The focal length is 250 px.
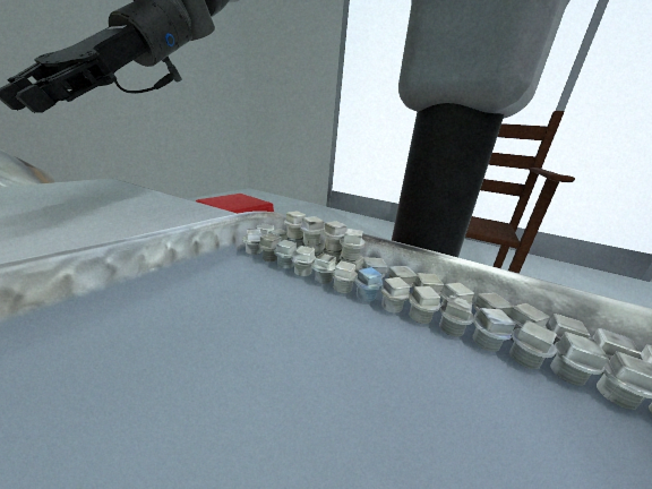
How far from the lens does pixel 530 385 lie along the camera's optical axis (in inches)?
6.65

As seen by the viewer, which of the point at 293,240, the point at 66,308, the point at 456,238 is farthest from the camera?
the point at 456,238

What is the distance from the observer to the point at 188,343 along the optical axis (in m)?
0.179

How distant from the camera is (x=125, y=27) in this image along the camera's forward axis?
297 millimetres

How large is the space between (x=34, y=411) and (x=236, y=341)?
9.9 centimetres

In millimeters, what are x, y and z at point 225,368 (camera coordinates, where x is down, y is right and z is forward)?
(79, -63, 162)

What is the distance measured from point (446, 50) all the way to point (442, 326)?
355mm

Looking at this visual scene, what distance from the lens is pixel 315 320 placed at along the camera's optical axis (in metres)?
0.212

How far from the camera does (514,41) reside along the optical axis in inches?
11.52

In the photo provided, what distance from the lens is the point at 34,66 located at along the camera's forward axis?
27.3cm

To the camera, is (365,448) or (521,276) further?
(521,276)

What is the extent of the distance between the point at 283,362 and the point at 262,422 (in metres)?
0.040

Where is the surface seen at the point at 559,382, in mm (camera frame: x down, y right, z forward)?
(97, 164, 174)

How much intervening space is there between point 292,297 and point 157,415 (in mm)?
129

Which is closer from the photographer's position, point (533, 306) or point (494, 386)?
point (494, 386)

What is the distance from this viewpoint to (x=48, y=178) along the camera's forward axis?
90.9cm

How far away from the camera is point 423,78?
36.1 cm
